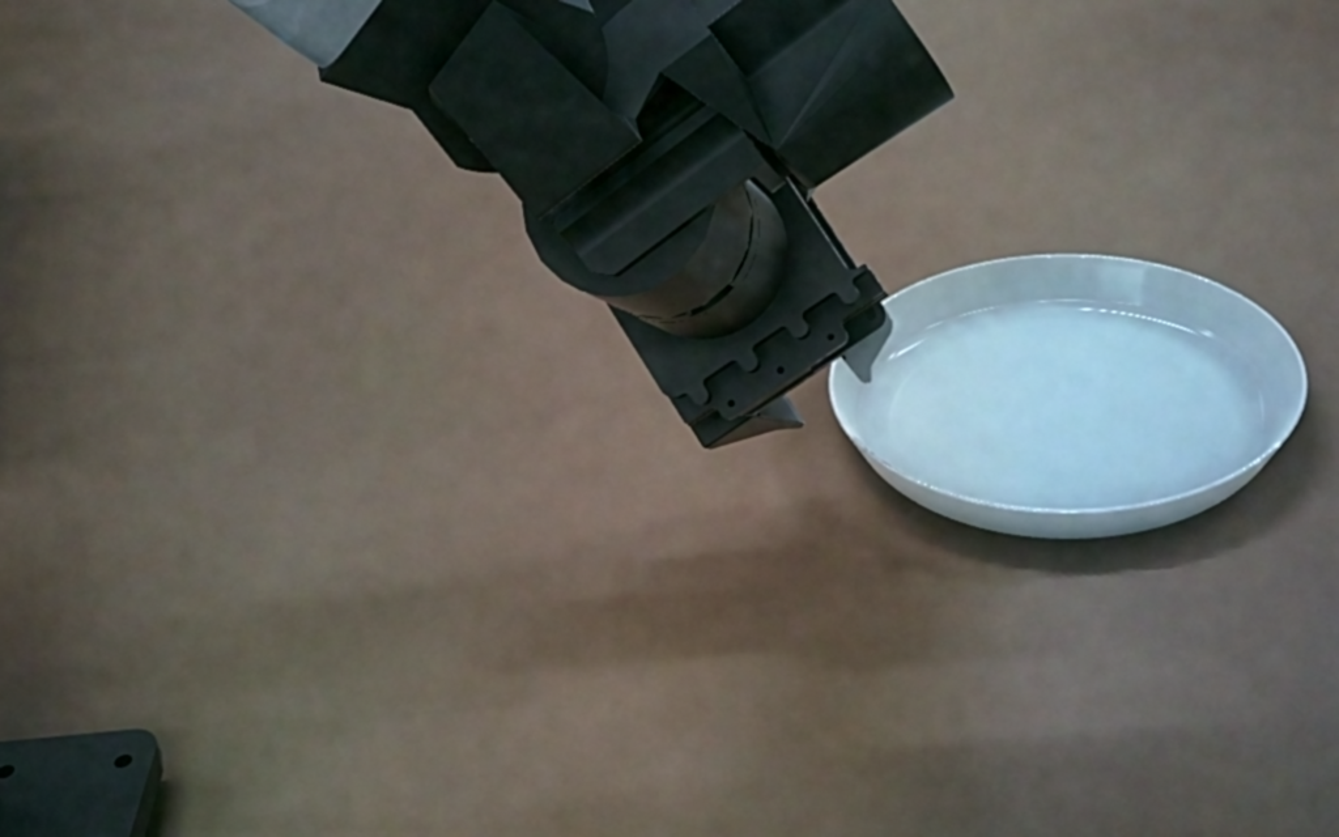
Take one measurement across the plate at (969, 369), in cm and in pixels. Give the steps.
Real size ≈ 18.4 cm
Edges: (830, 396), (1306, 396)
Apparent size = 1306 - 830 = 476 px
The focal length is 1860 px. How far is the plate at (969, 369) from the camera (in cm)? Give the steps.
Depth = focal length * real size / apparent size = 1860 * 18.4 / 476 = 71.9 cm
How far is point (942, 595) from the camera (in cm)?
66.8
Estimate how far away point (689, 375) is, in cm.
62.1
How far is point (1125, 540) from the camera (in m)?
0.682
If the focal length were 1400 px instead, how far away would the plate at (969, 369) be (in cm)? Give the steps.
Depth = focal length * real size / apparent size = 1400 * 18.4 / 476 = 54.1 cm
